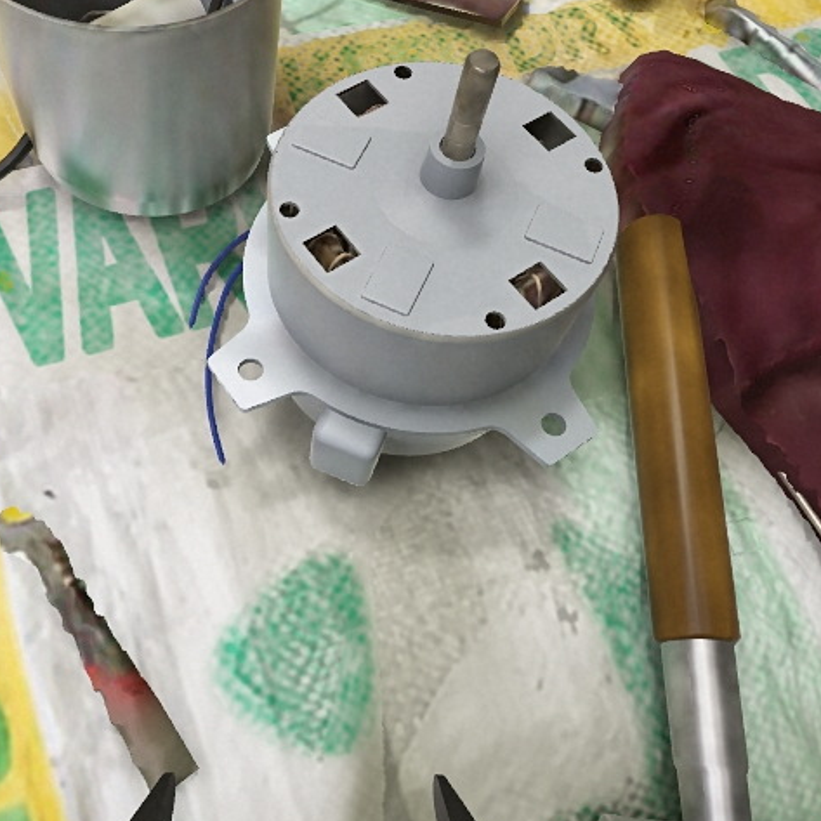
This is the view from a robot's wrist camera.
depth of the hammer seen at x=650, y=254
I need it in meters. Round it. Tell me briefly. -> It's 0.27 meters away.
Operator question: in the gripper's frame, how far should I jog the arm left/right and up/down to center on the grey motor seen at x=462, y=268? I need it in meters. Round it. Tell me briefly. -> It's 0.04 meters to the right and 0.09 meters up.
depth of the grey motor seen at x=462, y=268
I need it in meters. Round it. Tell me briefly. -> It's 0.19 meters away.
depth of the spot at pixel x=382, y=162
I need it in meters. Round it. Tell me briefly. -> It's 0.20 meters away.
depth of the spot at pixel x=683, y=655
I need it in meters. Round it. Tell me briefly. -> It's 0.22 meters away.
